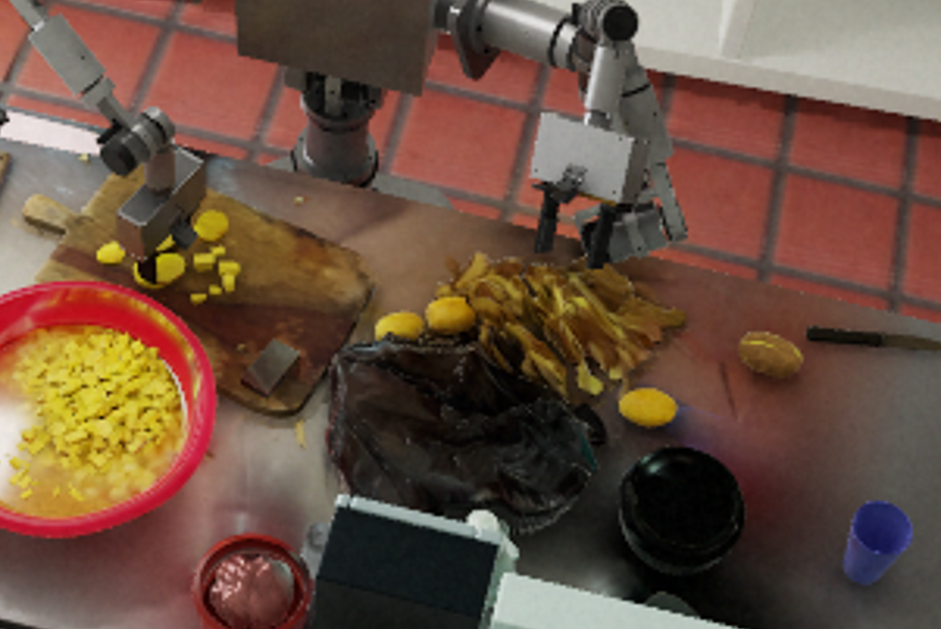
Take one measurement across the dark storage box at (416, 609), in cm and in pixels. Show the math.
Physical size ≈ 20.0 cm
Edges: (316, 584), (480, 625)
Size in pixels = √((480 - 316)² + (625 - 584)²) = 169 px
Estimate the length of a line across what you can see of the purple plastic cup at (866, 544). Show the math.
Physical size ≈ 11.2 cm
Edges: (844, 567), (901, 510)
Size in pixels = √((901 - 844)² + (567 - 510)²) = 81 px
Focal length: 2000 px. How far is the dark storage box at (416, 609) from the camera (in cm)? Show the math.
Depth = focal length · physical size / size in pixels = 2000 · 20.0 / 169 = 236.7 cm
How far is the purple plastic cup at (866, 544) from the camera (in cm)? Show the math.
Depth = focal length · physical size / size in pixels = 2000 · 11.2 / 81 = 276.5 cm
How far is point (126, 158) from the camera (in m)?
2.585
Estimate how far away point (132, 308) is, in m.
2.782
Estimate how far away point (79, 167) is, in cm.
305.2
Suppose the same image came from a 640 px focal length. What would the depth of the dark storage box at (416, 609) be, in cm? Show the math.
Depth = focal length · physical size / size in pixels = 640 · 20.0 / 169 = 75.7 cm
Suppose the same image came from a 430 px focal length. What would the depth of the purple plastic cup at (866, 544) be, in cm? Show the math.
Depth = focal length · physical size / size in pixels = 430 · 11.2 / 81 = 59.5 cm
